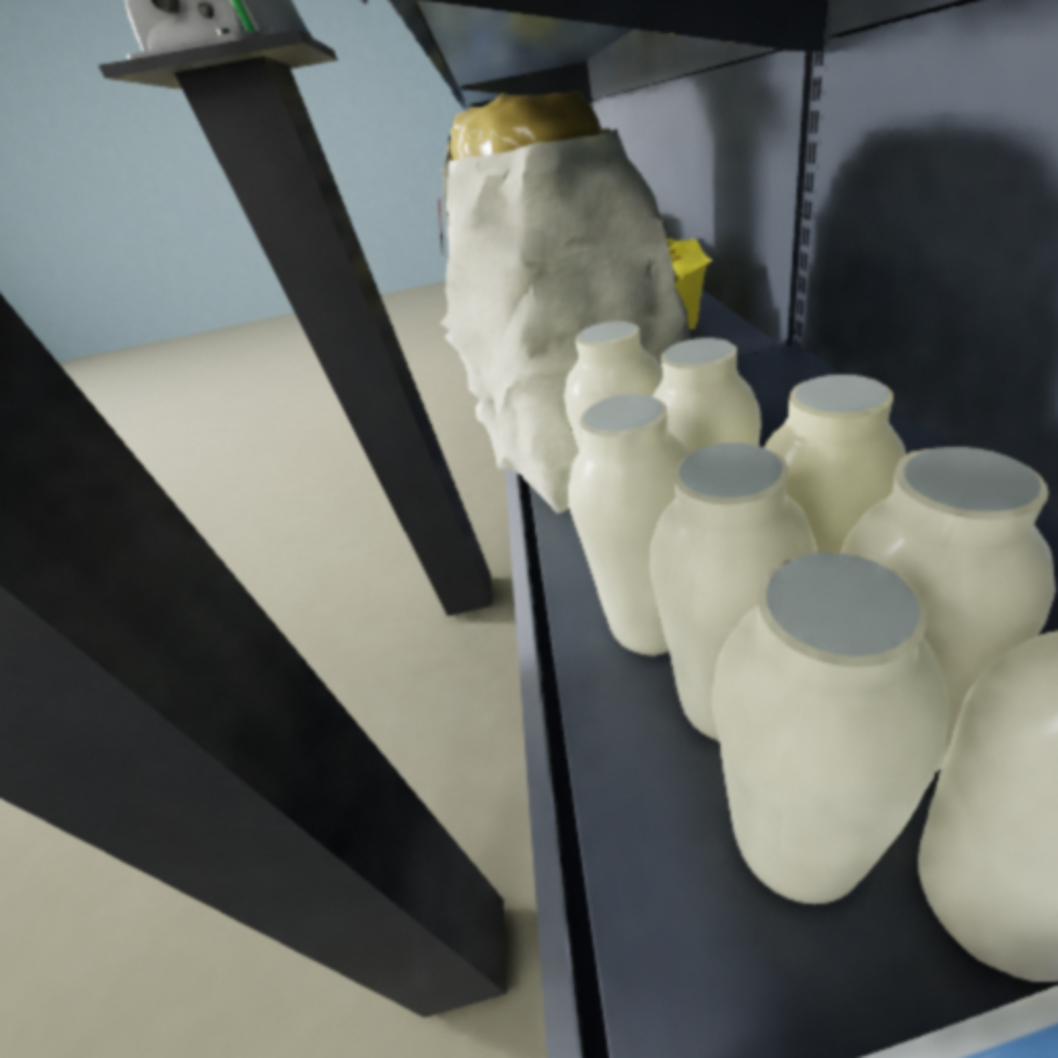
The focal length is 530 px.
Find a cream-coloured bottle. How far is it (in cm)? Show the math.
Position in the image: (816, 739)
Opposite edges: (720, 745), (948, 705)
Apparent size = √((948 − 720)² + (745 − 705)²) = 231 px
Real size ≈ 6.3 cm
Distance = focal length × real size / apparent size = 530 × 6.3 / 231 = 14.5 cm
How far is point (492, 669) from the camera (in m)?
1.163
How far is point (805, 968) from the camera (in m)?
0.194
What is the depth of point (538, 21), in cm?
66.4
